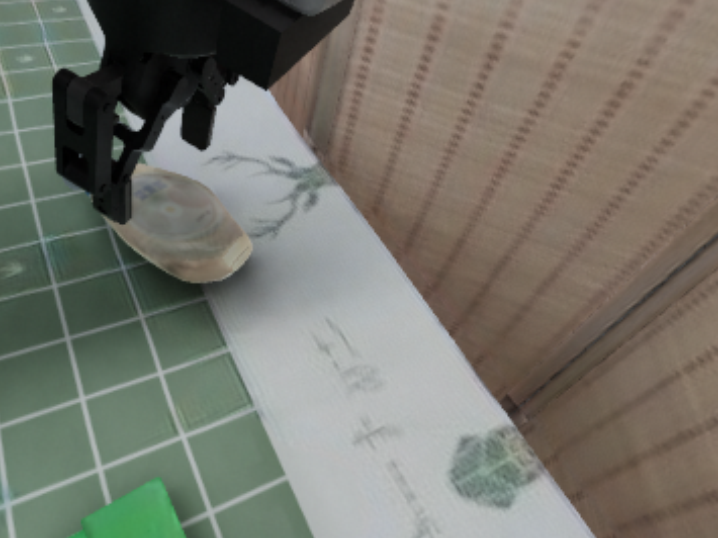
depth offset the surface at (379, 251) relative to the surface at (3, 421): 15.7 centimeters
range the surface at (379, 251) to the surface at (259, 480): 21.2 centimeters
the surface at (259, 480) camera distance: 27.7 centimeters
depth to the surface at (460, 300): 77.2 centimeters
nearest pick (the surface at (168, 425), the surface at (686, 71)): the surface at (168, 425)
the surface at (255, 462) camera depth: 28.4 centimeters
